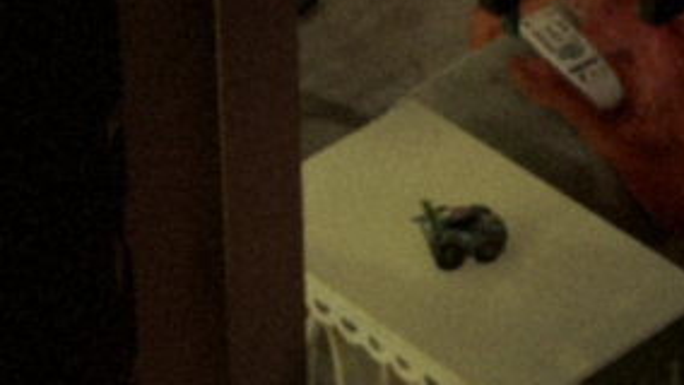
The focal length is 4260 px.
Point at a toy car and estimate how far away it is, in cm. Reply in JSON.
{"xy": [444, 229], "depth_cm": 406.3}
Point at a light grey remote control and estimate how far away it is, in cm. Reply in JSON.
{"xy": [552, 37], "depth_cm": 443.1}
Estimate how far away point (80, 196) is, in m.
3.242
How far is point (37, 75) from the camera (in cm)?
315.2
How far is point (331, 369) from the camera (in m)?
4.723
